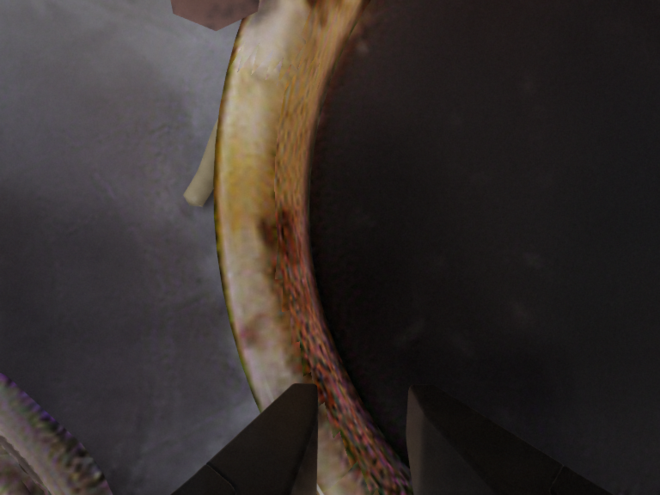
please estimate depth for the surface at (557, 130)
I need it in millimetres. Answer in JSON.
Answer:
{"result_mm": 161}
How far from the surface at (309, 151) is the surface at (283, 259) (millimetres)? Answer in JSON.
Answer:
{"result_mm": 33}
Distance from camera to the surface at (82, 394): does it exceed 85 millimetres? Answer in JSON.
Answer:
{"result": true}
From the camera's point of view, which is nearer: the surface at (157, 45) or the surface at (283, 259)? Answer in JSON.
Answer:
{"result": "surface at (283, 259)"}
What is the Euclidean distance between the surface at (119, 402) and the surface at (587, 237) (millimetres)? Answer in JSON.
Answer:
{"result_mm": 140}
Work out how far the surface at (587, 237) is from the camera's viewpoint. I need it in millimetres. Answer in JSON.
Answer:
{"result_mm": 158}
